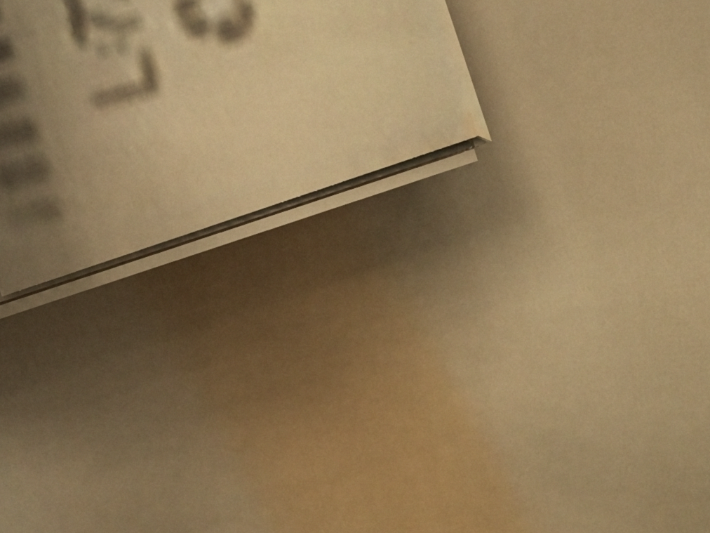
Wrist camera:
the surface at (233, 352) depth value: 28 cm
the surface at (616, 322) vs the surface at (22, 252) closest: The surface at (22, 252)
measured depth of the surface at (647, 88): 29 cm
depth of the surface at (569, 475): 29 cm
